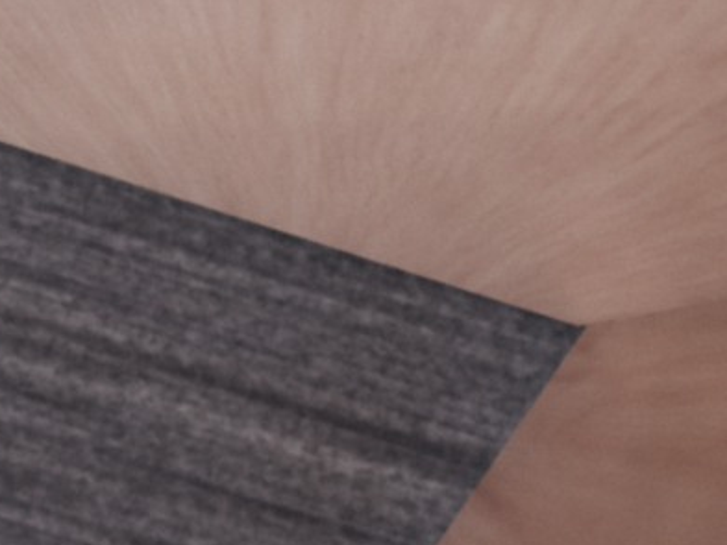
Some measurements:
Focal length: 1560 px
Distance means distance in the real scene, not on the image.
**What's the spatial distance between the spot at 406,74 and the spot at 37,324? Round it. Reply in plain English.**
Straight-line distance, the spot at 406,74 to the spot at 37,324: 61 centimetres.

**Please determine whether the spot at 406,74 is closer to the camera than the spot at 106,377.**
Yes.

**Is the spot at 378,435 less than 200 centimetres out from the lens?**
Yes.

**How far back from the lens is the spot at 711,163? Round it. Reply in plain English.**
From the lens, the spot at 711,163 is about 39 centimetres away.

